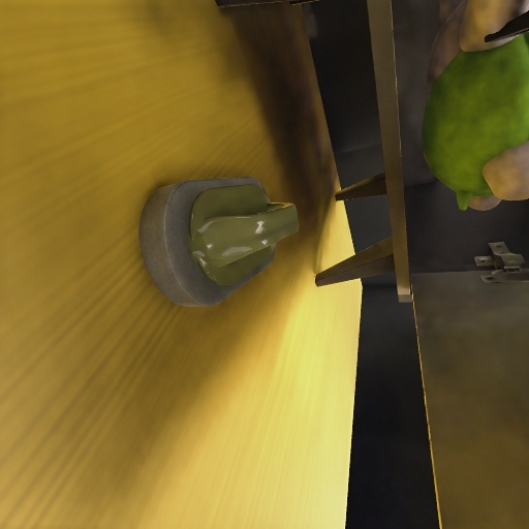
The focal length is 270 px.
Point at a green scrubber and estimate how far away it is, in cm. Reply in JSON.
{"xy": [182, 258], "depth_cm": 14.4}
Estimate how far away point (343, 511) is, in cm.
48.2
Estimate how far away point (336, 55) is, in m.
0.590
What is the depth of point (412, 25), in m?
0.398
